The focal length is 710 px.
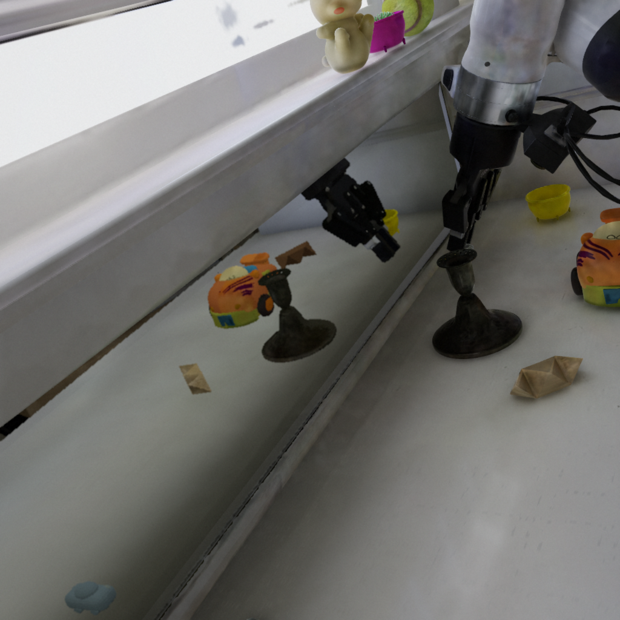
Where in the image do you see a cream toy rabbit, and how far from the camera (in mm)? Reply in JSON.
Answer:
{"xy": [339, 23], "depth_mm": 703}

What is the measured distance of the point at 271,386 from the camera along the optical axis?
634 millimetres

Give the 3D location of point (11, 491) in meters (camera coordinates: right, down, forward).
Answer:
(-0.175, 0.107, 0.415)

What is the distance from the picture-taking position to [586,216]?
0.938 meters

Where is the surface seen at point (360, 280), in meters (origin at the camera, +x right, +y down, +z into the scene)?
(0.056, -0.032, 0.782)

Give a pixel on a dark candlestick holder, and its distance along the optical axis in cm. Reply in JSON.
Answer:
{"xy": [455, 339], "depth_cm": 73.2}

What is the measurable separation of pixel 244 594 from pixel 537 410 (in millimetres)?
285

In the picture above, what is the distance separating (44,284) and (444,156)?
0.715 metres

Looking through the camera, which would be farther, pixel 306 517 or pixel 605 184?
pixel 605 184

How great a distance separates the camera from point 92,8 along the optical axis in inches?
19.52

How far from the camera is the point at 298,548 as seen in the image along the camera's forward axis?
1.797 feet

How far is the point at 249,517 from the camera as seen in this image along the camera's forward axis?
584mm

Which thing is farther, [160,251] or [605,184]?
[605,184]

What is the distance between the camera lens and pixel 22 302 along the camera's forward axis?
399 millimetres

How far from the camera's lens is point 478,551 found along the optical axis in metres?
0.488

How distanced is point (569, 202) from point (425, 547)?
61.0cm

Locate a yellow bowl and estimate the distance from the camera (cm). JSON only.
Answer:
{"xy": [559, 201], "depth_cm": 94.3}

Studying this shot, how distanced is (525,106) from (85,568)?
611mm

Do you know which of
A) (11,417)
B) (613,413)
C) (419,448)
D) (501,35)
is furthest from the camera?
(501,35)

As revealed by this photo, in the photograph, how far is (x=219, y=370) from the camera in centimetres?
57.6
